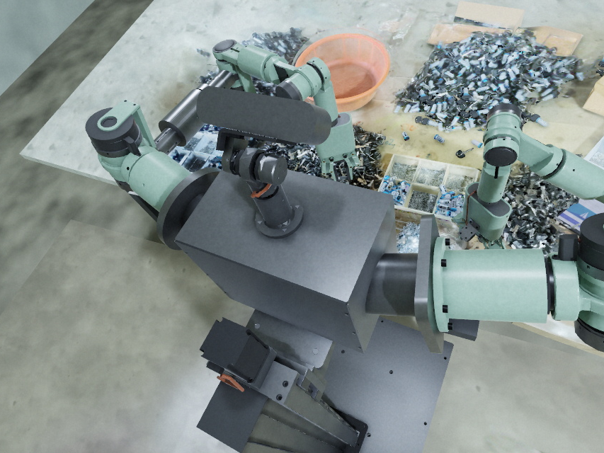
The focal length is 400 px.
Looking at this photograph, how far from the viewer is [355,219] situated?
53.3 cm

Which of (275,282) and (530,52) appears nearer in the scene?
(275,282)

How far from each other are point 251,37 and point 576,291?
5.321 ft

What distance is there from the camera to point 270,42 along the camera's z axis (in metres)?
1.593

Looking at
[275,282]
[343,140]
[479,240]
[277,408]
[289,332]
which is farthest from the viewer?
[479,240]

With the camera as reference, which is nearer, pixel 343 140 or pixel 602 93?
pixel 343 140

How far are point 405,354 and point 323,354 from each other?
88.3 cm

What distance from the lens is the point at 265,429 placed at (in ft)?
2.030

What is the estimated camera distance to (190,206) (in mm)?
685

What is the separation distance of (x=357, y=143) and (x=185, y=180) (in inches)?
28.00

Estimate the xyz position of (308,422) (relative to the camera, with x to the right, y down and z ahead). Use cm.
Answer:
(1.3, 40.4, 83.0)

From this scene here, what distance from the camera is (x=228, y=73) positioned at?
997 mm

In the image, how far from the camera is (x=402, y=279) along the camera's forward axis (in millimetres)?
536

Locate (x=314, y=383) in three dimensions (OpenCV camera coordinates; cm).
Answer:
(2.1, 25.8, 66.1)

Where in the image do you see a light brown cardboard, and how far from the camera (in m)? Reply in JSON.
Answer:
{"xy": [549, 39], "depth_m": 1.317}

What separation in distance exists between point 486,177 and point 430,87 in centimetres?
67.3

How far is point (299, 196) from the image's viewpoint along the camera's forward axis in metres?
0.574

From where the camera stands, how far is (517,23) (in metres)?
1.355
